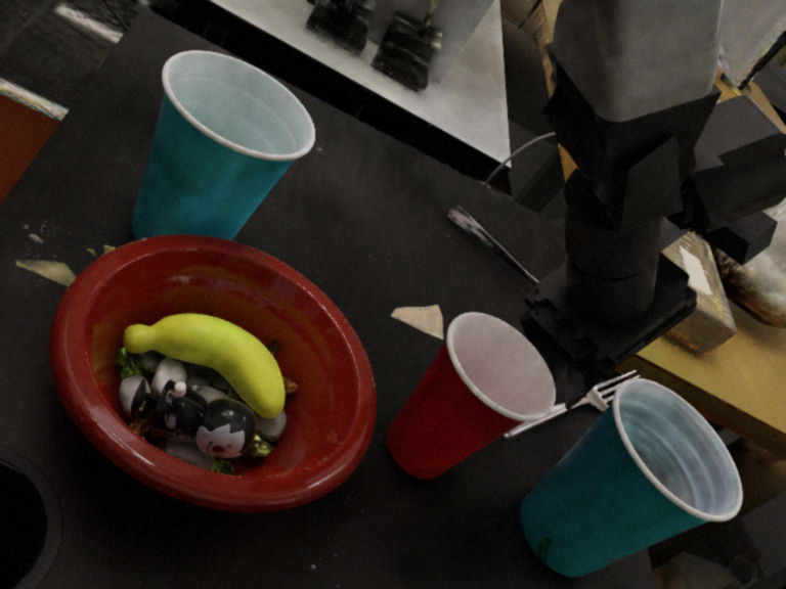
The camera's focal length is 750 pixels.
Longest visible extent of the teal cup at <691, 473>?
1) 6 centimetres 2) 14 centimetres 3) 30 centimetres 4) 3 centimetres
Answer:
2)
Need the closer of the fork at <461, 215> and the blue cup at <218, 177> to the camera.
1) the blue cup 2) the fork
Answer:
1)
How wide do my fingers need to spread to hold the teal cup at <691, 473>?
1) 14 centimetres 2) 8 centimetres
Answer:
2)
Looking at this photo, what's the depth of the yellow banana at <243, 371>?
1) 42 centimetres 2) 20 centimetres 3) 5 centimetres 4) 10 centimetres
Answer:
1)
